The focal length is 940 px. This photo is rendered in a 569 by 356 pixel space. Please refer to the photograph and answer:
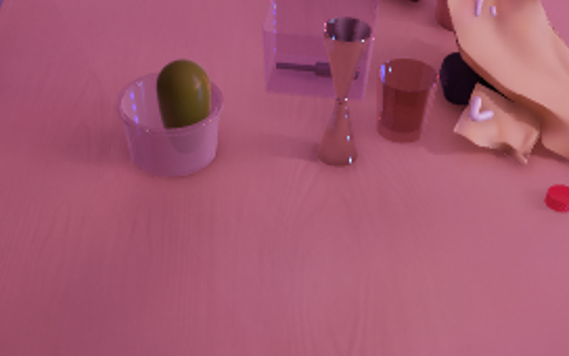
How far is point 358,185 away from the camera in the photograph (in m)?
1.01

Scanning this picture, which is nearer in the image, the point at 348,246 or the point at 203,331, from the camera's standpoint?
the point at 203,331

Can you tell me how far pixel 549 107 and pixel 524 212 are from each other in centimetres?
13.9

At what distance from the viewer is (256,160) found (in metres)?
1.03

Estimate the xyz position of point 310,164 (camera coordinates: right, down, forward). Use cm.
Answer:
(2.9, -1.5, 103.1)

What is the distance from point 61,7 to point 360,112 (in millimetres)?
457

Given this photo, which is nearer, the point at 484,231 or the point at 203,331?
the point at 203,331

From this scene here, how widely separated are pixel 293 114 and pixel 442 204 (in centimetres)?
22.0

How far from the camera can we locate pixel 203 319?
85.1 centimetres

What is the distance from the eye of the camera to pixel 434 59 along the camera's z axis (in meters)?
1.20

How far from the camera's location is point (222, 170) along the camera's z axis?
1019 millimetres

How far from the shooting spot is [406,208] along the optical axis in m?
0.98

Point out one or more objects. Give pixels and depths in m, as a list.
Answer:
- metal jigger (344,30): 0.971 m
- tumbler (400,122): 1.044 m
- crumpled tan bag (490,11): 1.114 m

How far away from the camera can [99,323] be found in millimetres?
844

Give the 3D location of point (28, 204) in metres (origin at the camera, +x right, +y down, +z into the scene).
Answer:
(-0.265, 0.027, 0.968)

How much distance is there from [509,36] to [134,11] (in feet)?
1.64

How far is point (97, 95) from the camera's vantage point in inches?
44.26

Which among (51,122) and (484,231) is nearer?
(484,231)
